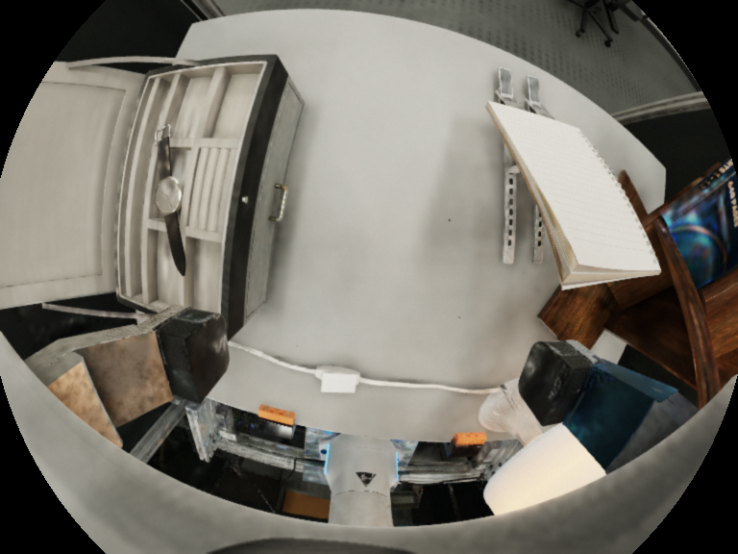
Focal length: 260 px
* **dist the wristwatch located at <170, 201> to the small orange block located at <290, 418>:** 32.7 cm.
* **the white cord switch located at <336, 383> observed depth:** 31.3 cm.
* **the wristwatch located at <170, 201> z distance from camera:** 17.6 cm.
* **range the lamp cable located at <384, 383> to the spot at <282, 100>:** 34.6 cm.
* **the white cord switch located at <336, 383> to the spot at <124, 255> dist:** 29.6 cm.
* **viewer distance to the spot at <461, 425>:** 36.6 cm.
